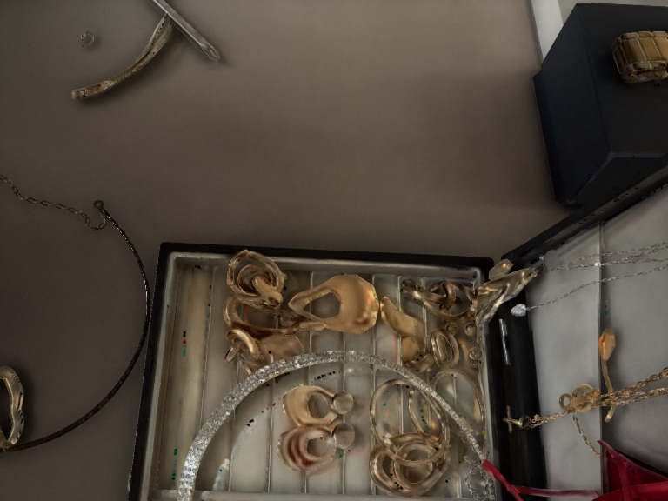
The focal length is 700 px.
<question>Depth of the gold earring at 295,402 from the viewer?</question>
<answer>Roughly 29.3cm</answer>
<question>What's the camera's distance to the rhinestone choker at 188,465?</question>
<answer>Roughly 27.7cm</answer>
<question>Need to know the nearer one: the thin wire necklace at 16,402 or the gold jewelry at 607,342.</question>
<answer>The gold jewelry</answer>
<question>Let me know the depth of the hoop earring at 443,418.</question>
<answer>Roughly 29.3cm</answer>
